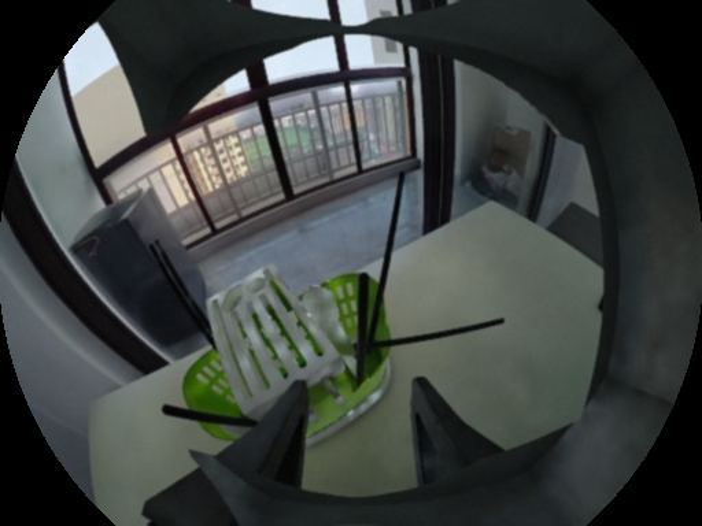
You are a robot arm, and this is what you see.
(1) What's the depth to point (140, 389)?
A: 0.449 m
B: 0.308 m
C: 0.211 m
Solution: B
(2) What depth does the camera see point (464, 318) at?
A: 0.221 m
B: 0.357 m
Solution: B
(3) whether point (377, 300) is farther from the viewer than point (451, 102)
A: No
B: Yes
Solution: A
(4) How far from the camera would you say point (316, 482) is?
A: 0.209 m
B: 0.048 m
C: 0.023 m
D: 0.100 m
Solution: A
